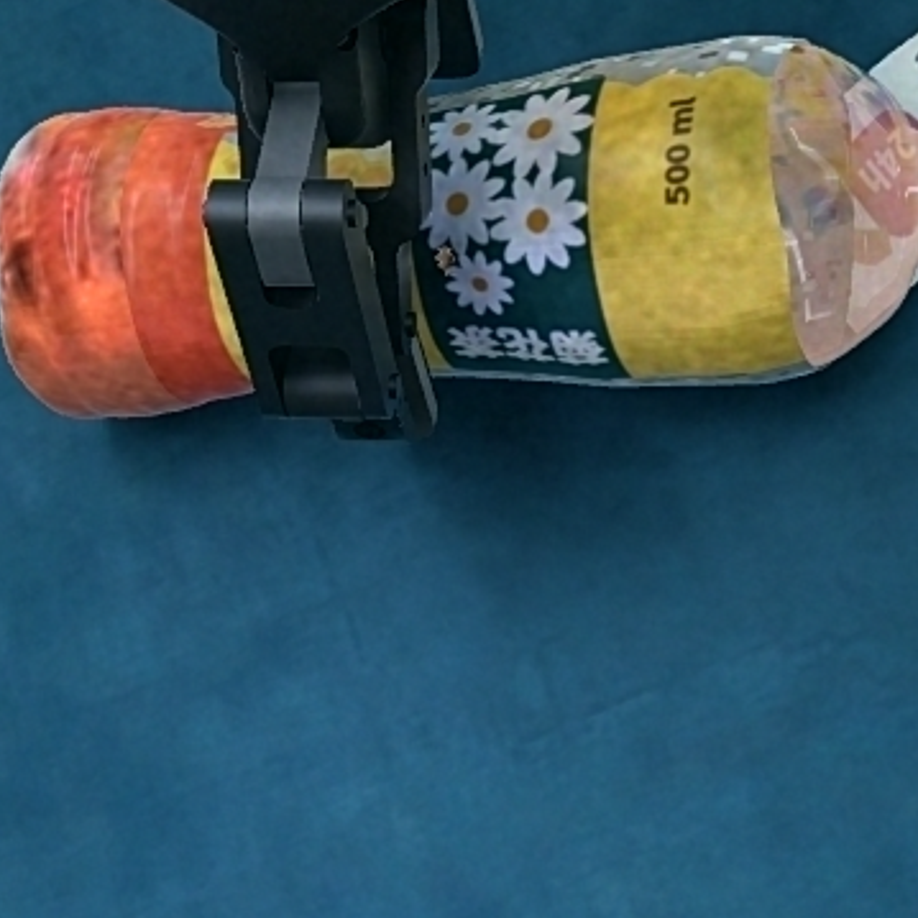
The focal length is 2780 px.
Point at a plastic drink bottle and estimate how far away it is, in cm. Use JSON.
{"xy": [758, 221], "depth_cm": 52.3}
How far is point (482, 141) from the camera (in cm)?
55.0
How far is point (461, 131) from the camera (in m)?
0.55
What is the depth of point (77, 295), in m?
0.58
